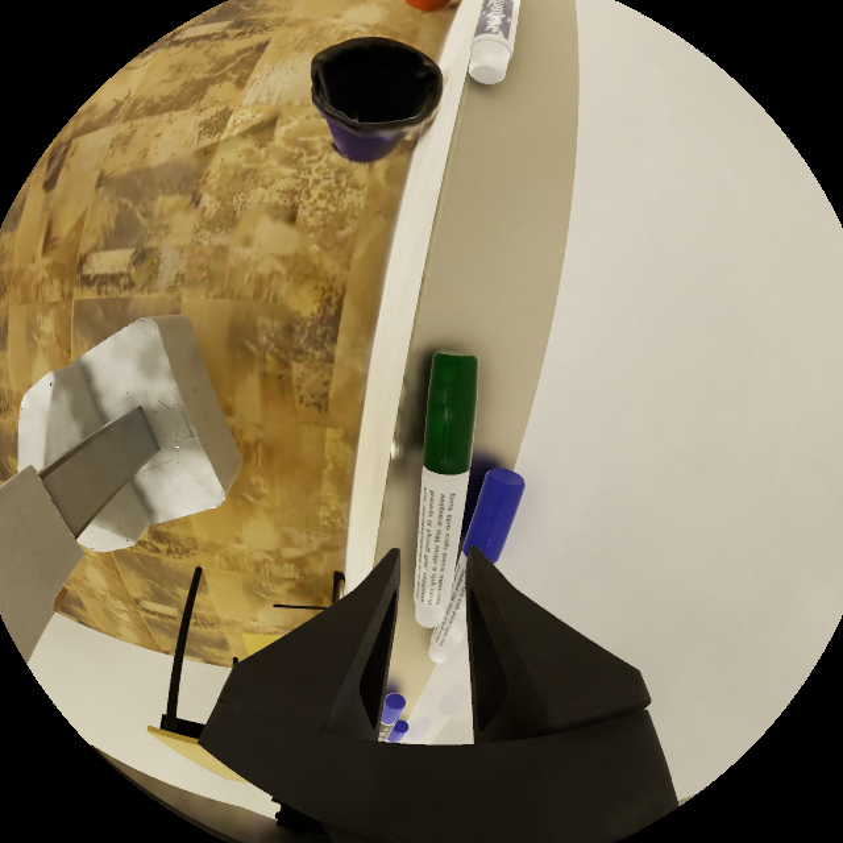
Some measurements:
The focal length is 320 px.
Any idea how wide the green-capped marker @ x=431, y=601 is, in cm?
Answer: roughly 1.7 centimetres
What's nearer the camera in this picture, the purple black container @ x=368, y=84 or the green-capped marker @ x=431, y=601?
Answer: That's the green-capped marker.
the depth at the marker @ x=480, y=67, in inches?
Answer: I'd say 2.6 inches.
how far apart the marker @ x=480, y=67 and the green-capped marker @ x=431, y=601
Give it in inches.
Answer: They're about 9.1 inches apart.
